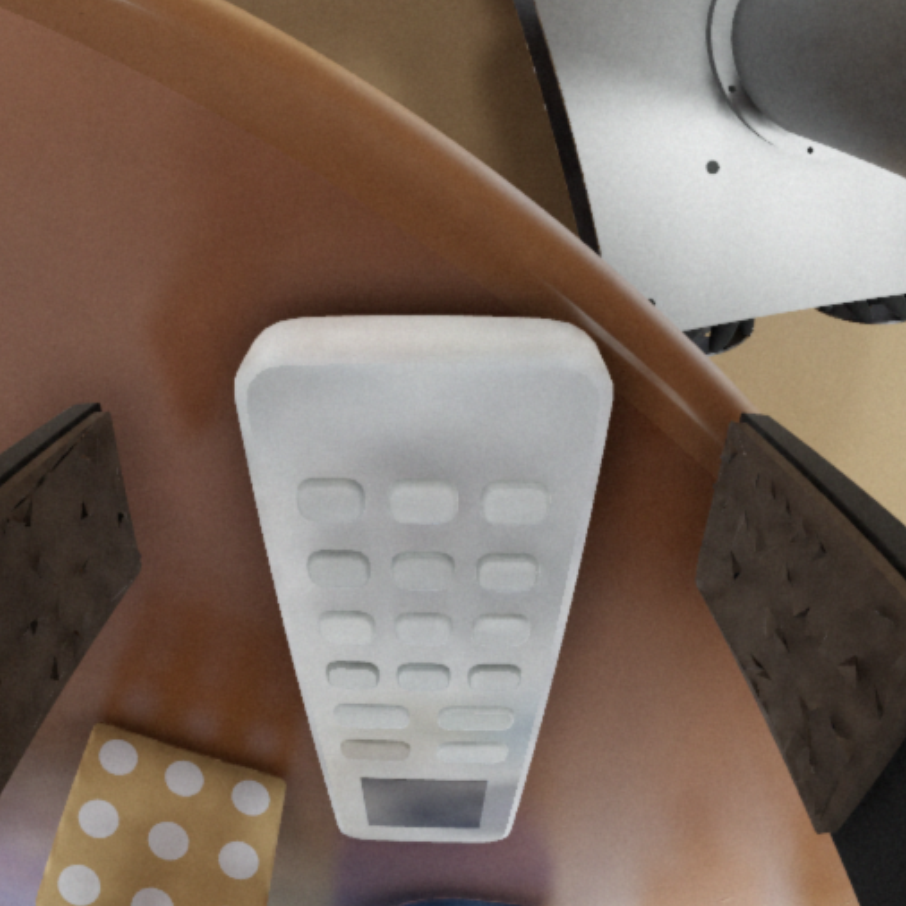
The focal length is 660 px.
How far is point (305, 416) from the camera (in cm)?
7.8
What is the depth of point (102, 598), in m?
0.078
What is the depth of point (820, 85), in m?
0.282
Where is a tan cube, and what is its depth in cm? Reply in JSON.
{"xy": [167, 824], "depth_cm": 14.7}
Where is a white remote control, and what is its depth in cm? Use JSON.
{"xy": [480, 473], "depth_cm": 8.3}
